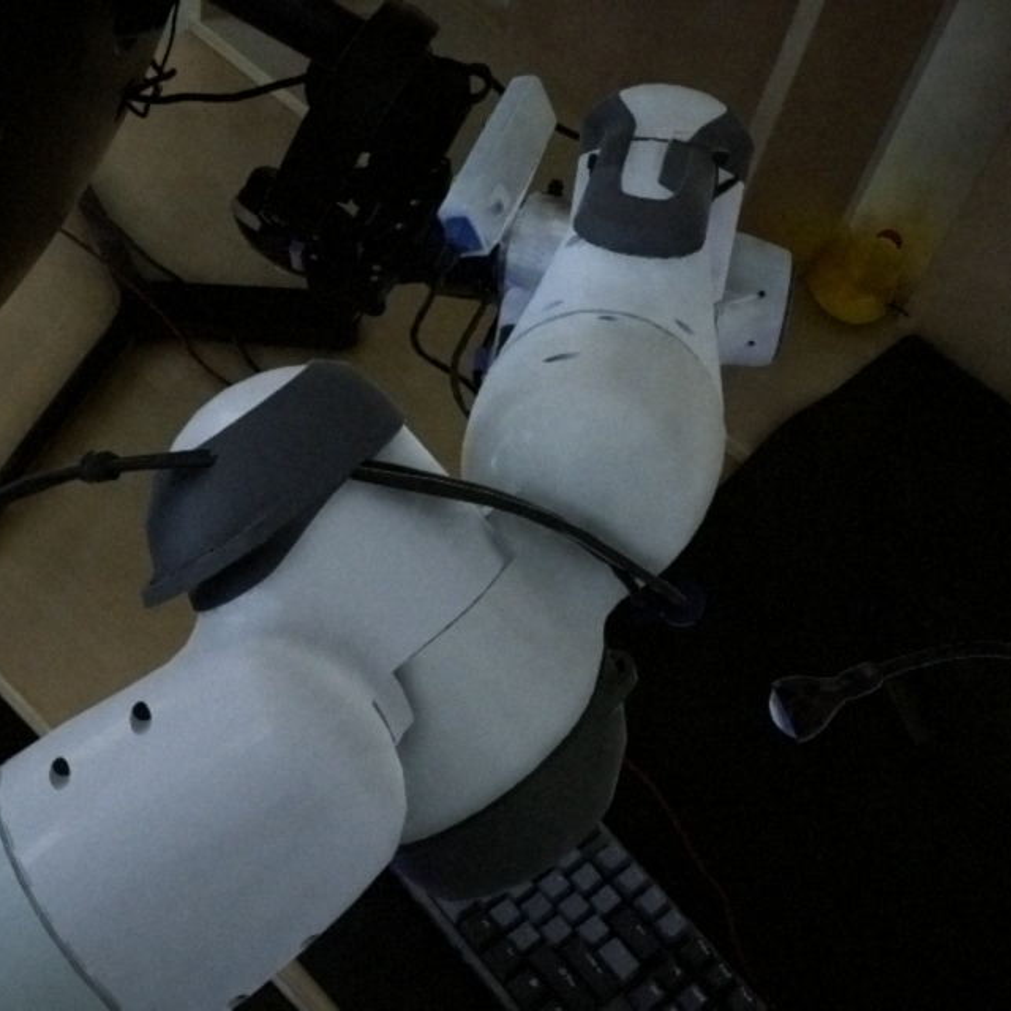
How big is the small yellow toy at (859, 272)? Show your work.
Actual size ≈ 8.0 cm
Edge pixels: (812, 260), (897, 283)
Size in pixels = sqrt((897 - 812)^2 + (283 - 260)^2) = 88 px
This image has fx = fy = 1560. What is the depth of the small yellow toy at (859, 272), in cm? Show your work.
Depth = focal length * actual size / size in pixels = 1560 * 8.0 / 88 = 141.8 cm
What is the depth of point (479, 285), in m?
1.019
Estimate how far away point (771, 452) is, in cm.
128.6
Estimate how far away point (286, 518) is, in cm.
52.7
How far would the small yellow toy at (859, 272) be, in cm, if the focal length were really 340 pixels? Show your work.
Depth = focal length * actual size / size in pixels = 340 * 8.0 / 88 = 30.9 cm
